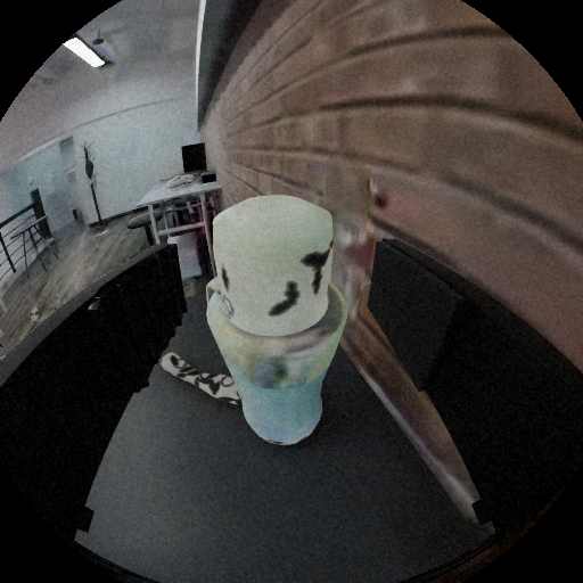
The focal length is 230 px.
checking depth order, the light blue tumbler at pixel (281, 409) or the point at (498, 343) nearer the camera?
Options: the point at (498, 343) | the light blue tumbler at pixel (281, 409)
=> the point at (498, 343)
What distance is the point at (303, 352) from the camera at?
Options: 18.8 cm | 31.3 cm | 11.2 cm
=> 11.2 cm
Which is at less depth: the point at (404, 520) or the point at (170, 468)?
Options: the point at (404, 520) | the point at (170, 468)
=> the point at (404, 520)
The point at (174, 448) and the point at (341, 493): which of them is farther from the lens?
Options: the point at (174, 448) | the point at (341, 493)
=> the point at (174, 448)
